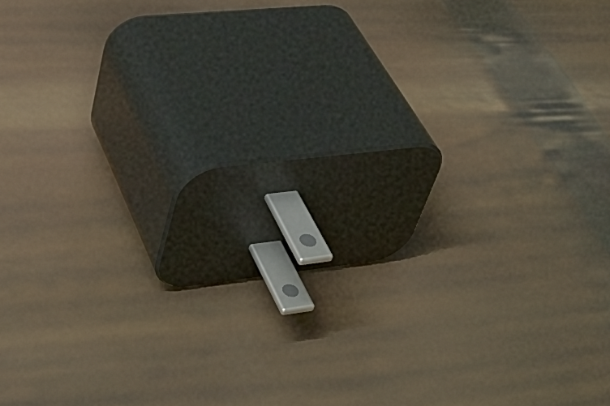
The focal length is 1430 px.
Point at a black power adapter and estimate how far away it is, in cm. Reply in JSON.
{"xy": [210, 122], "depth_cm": 24.9}
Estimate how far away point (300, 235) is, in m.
0.244
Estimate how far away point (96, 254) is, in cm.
26.3
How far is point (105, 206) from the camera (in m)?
0.273
